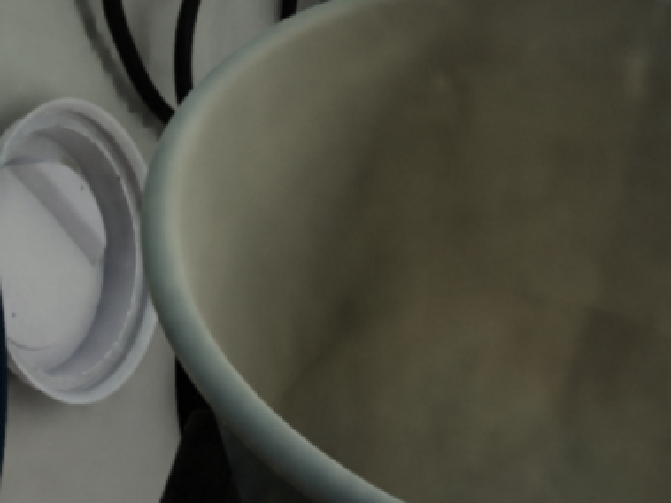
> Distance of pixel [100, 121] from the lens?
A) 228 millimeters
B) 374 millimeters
B)
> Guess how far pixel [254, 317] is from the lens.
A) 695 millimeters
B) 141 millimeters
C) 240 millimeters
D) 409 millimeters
B)
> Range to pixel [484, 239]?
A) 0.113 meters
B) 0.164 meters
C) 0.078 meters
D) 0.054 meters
B)
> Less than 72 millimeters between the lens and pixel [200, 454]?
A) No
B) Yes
A)
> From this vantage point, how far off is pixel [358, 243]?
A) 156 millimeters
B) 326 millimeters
A)
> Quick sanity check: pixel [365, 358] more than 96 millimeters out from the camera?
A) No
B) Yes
B)
